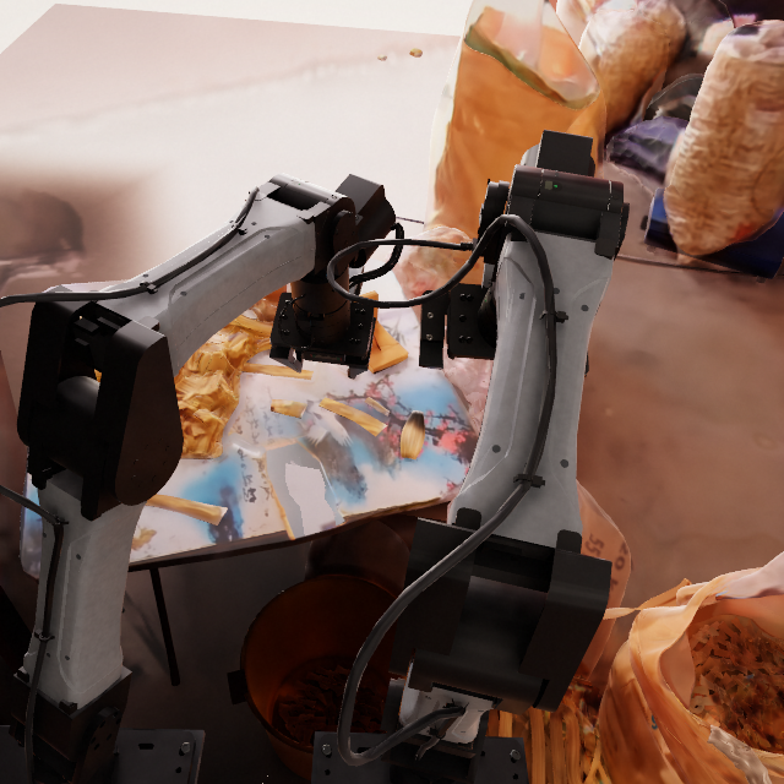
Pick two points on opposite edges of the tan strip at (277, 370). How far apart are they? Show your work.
Real span ≈ 10.6 cm
Opposite edges: (242, 367), (312, 374)
Apparent span = √((312 - 242)² + (374 - 367)²) = 70 px
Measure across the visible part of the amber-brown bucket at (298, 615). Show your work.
Real span ≈ 24.9 cm
Opposite edges: (266, 732), (339, 575)
Apparent span = √((339 - 266)² + (732 - 575)²) = 173 px
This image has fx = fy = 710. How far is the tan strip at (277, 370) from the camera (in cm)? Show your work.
Distance = focal length · real span / apparent span = 710 · 10.6 / 70 = 107.5 cm
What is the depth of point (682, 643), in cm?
88.1
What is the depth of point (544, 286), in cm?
37.5
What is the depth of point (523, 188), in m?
0.42
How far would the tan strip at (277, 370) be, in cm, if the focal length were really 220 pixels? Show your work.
Distance = focal length · real span / apparent span = 220 · 10.6 / 70 = 33.3 cm
